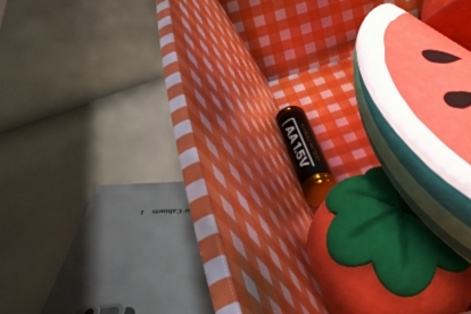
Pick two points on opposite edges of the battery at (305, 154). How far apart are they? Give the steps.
Physical size ≈ 1.4 cm
Edges: (291, 160), (321, 148)
Size in the image = √((321 - 291)² + (160 - 148)²) = 32 px
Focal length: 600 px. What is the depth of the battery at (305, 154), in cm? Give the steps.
Depth = focal length · physical size / size in the image = 600 · 1.4 / 32 = 26.2 cm
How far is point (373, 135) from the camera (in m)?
0.165
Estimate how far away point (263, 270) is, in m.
0.129
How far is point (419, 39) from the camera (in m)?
0.175
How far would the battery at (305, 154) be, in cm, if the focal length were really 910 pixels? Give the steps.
Depth = focal length · physical size / size in the image = 910 · 1.4 / 32 = 39.8 cm
